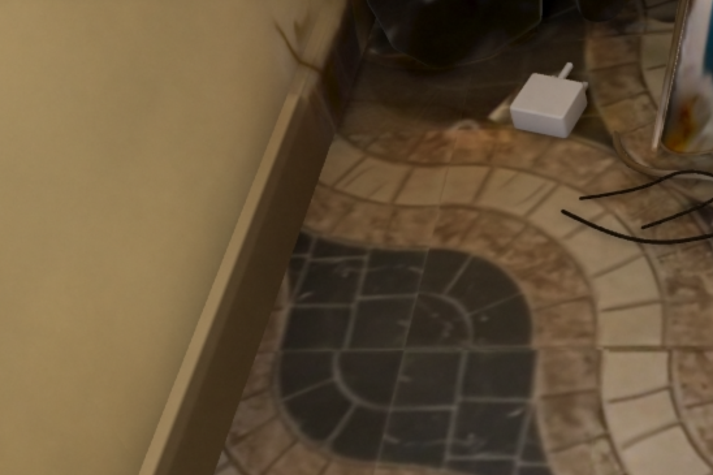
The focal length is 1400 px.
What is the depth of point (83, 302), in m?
1.014
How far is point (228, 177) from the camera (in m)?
1.230
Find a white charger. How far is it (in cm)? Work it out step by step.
Location: (541, 115)
Opposite edges: (524, 84), (578, 117)
Size in pixels = sqrt((578 - 524)^2 + (117 - 84)^2) = 63 px
Real size: about 6.2 cm
Distance = focal length * real size / size in pixels = 1400 * 6.2 / 63 = 137.8 cm
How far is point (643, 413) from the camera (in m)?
1.108
